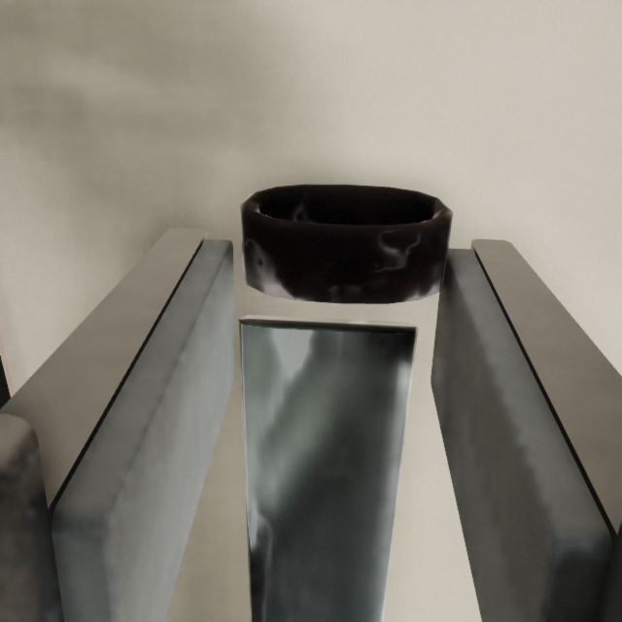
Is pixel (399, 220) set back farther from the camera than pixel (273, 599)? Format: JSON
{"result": false}

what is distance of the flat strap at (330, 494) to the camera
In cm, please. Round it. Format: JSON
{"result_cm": 10}

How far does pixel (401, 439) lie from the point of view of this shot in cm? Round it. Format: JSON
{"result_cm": 10}

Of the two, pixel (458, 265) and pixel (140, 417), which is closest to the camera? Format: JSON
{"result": "pixel (140, 417)"}

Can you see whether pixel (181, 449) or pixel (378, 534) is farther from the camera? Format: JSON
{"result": "pixel (378, 534)"}

